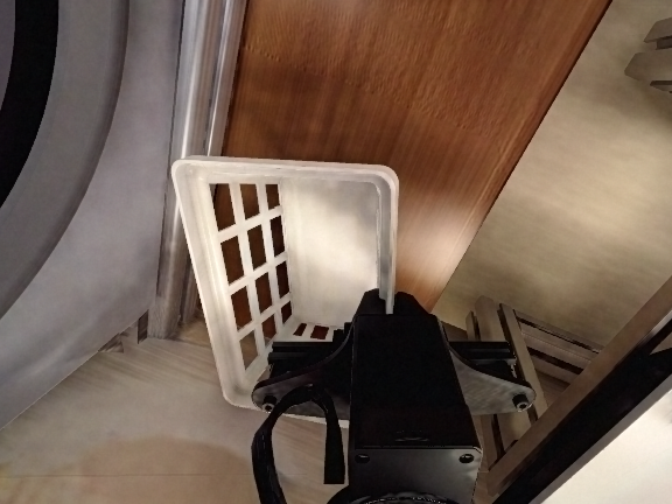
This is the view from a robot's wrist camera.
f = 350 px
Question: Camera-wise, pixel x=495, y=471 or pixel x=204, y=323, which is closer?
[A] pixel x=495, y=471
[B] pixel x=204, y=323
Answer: [A]

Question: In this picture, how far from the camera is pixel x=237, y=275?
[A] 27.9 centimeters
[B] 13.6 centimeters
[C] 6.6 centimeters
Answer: [A]

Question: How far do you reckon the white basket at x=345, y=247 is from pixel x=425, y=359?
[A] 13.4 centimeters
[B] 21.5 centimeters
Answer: [A]

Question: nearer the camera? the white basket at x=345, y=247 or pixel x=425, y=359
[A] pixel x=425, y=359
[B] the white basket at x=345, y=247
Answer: [A]

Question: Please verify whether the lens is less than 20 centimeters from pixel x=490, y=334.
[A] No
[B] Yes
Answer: [A]

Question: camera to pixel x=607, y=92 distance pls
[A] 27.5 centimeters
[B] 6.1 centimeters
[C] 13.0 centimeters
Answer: [A]

